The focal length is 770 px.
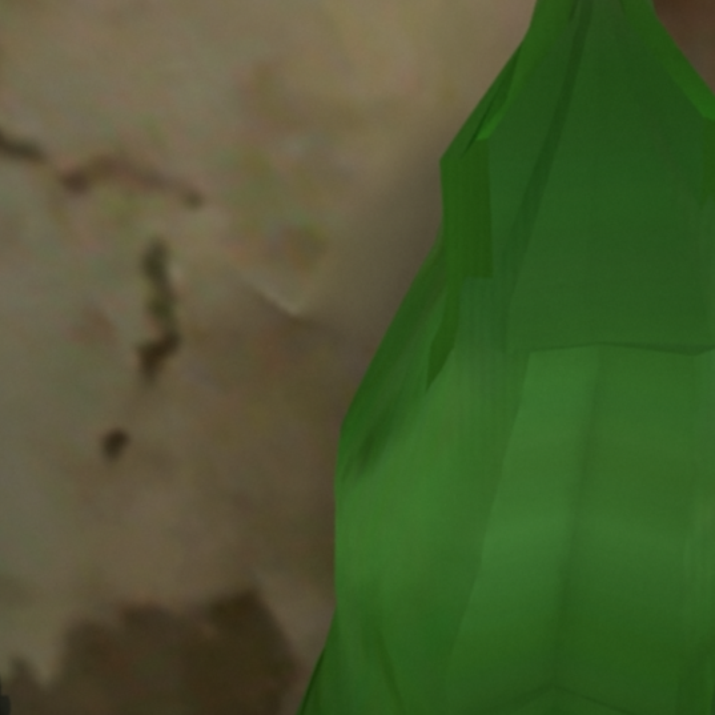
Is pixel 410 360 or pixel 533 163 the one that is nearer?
pixel 533 163

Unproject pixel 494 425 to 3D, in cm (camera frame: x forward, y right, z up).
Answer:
(8.2, 1.5, -0.7)

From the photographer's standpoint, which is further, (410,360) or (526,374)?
(410,360)

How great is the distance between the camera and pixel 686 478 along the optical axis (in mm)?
82

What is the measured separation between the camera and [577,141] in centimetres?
7.6

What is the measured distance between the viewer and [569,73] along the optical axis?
2.93 inches

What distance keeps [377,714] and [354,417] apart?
0.142 feet

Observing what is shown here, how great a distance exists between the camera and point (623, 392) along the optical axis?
0.082 m

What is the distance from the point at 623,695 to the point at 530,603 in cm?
1.7

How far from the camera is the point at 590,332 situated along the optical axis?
0.082 metres

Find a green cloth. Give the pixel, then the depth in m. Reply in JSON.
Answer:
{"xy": [602, 404], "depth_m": 0.084}

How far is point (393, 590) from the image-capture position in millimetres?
94

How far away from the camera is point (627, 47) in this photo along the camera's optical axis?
7.4cm

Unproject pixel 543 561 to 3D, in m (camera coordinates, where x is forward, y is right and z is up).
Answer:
(0.089, 0.021, -0.023)

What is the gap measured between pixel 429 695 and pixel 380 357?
0.054 metres

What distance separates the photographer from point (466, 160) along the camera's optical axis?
0.080 m
